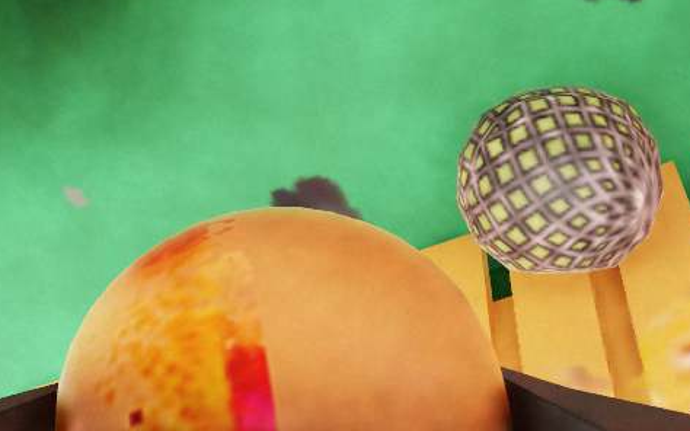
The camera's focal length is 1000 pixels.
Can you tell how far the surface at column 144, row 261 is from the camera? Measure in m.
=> 0.156
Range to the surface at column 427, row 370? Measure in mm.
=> 137
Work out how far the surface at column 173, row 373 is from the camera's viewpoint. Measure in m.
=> 0.133
